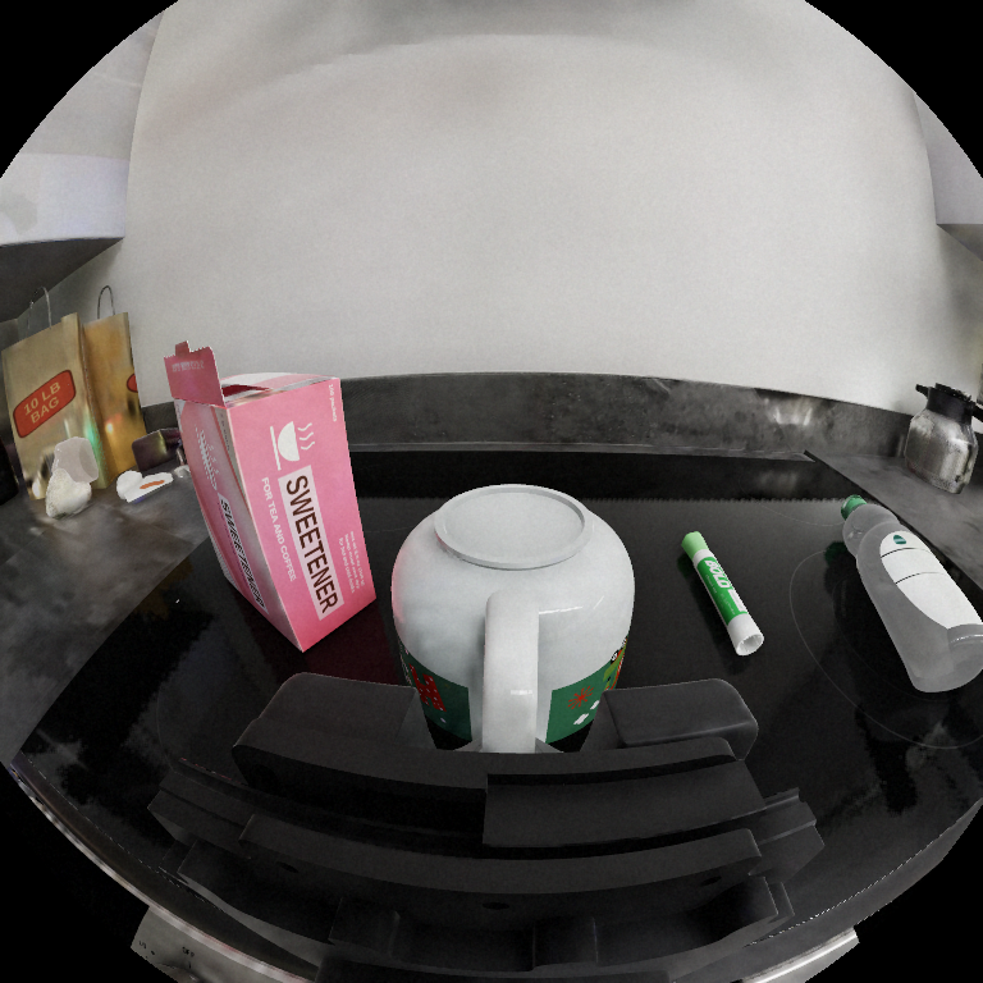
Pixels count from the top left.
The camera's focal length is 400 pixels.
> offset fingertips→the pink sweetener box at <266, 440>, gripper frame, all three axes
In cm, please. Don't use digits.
left: twelve centimetres, up: eleven centimetres and forward: five centimetres
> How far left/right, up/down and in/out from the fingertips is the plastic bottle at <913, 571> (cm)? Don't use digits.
right: twenty-nine centimetres, up: four centimetres and forward: five centimetres
